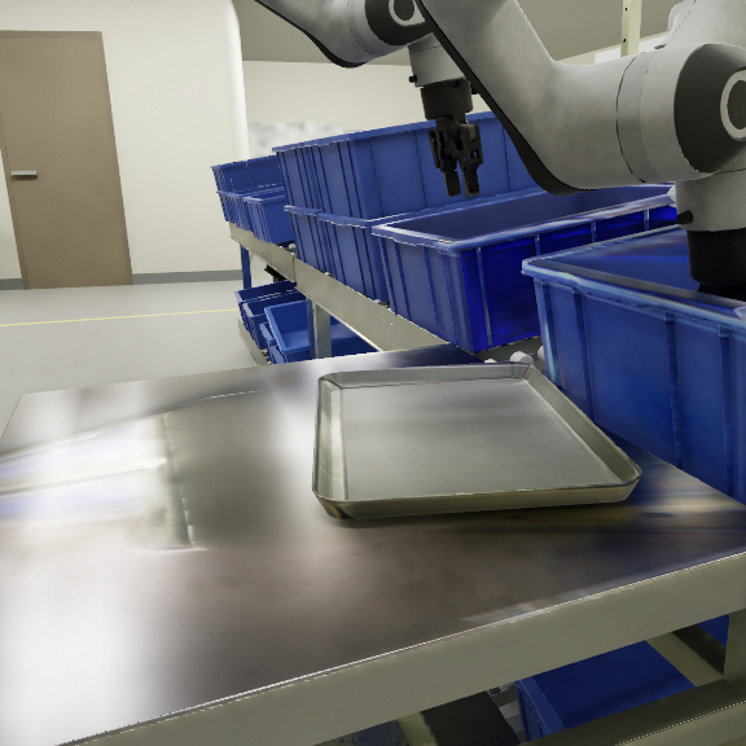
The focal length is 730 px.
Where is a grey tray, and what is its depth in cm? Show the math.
Location: (504, 444)
Opposite edges: (313, 447), (600, 429)
Span in pixels = √((600 − 313)² + (447 − 429)²) = 288 px
Physical span ≈ 26.5 cm
Depth = focal length × physical span / span in pixels = 730 × 26.5 / 288 = 67.2 cm
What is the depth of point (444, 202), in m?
1.501
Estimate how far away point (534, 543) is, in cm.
51.2
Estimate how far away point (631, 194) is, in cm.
133.5
